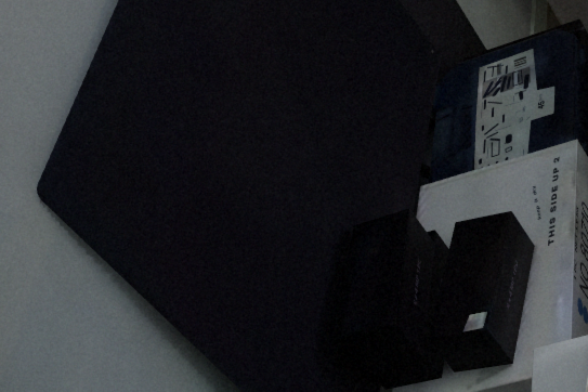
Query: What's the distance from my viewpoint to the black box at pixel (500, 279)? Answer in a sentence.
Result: The photo places the black box at pixel (500, 279) at a depth of 1.92 m.
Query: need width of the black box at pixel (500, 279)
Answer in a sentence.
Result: The breadth of the black box at pixel (500, 279) is about 0.12 m.
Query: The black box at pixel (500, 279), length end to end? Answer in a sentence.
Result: Measured end to end, the black box at pixel (500, 279) is approximately 0.22 m.
